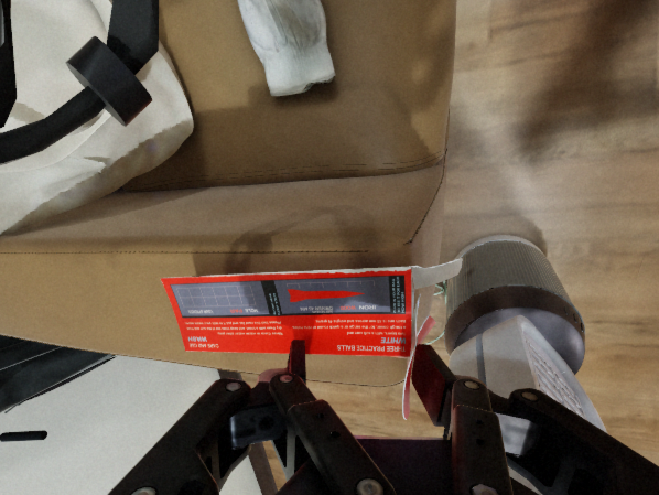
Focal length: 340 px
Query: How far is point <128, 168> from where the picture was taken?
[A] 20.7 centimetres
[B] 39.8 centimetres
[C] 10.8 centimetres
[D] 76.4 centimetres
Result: B
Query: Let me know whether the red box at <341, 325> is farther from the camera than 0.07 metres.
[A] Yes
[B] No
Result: A
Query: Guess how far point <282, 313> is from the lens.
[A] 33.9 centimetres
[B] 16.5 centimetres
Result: B
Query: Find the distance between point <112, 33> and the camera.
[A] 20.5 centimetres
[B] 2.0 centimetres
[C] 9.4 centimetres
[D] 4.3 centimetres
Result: C
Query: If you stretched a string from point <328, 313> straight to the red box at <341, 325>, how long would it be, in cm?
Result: 0.8 centimetres
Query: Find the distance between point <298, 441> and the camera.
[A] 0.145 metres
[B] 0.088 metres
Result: B
